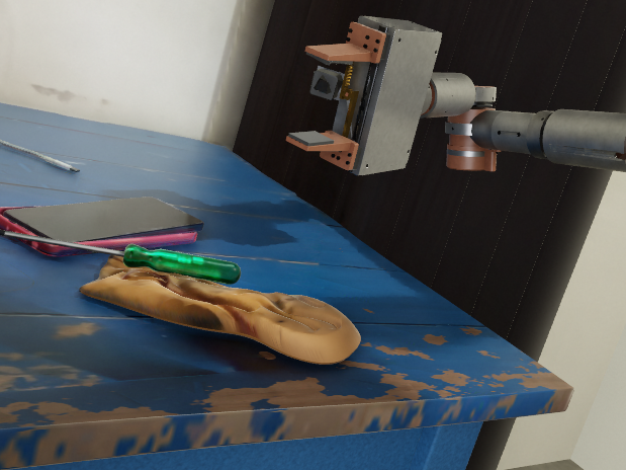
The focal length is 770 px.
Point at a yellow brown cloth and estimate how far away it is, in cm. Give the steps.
Pixel: (291, 334)
Endpoints: (101, 269), (358, 344)
Size in the image = sqrt((358 - 101)^2 + (344 - 269)^2) = 268 px
True size: about 20.2 cm
Depth = focal length * true size / size in the image = 770 * 20.2 / 268 = 58.0 cm
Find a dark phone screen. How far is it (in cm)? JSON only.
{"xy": [145, 211], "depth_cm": 71.5}
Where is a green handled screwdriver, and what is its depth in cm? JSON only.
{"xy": [161, 257], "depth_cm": 60.1}
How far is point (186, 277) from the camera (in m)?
0.607
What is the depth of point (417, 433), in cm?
67.9
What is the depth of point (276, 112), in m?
1.190
